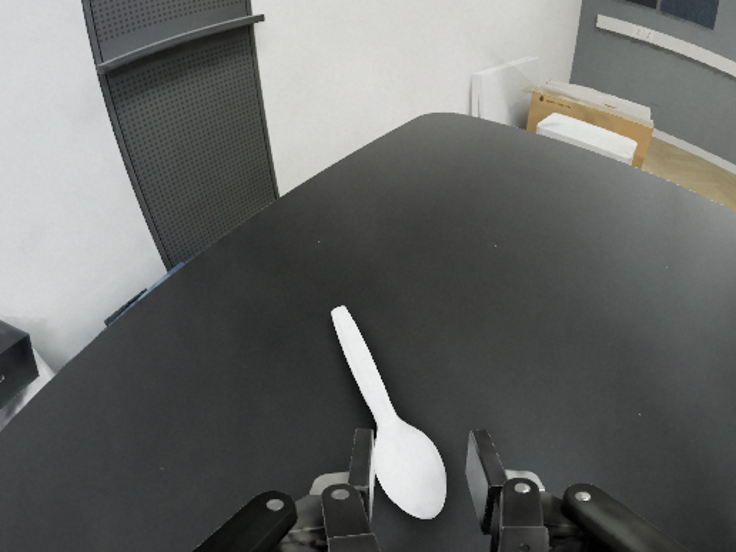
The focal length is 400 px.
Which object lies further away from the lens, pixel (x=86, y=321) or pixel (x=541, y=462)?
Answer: pixel (x=86, y=321)
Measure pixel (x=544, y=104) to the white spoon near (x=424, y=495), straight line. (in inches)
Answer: 69
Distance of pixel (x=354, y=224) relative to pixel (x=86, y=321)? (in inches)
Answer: 23
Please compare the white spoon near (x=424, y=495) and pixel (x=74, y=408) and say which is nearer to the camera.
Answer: white spoon near (x=424, y=495)
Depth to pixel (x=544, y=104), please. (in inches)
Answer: 59
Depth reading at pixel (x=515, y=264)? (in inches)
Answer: 11
